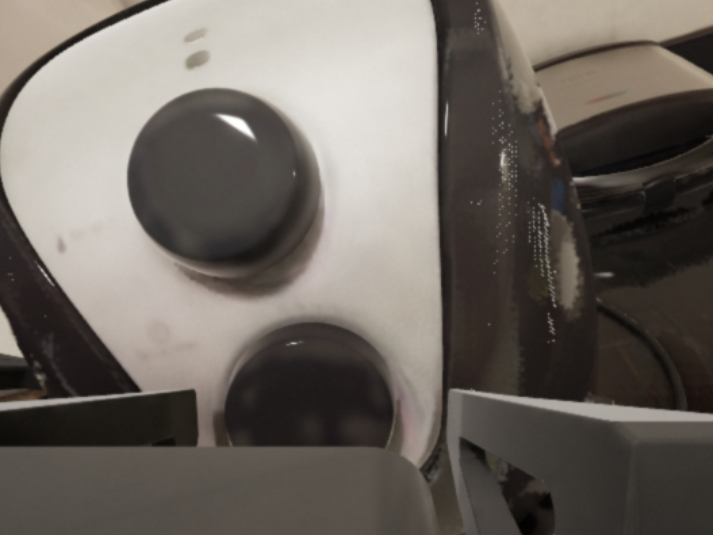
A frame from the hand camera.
How far back is the dark cord at (x=656, y=344) relative to the point at (x=150, y=31), as seen by the camera? Report lengths in mm. 199
How far off is the point at (x=600, y=302) from whoever took this picture? Report lengths in mm. 408
What's the camera depth reading for the point at (x=443, y=310)? Report lengths in mm. 131
How far back from the lens is the point at (x=526, y=206)? Report lengths in mm. 137
Between the point at (x=150, y=31) and the dark cord at (x=656, y=344), what's the distance? Report lengths in mm. 385
What's the range from the camera to the point at (x=318, y=333)? Report lengths in mm. 121
What is the true 3D distance from the point at (x=318, y=333) to the point at (x=490, y=138)? Report lengths in mm. 70
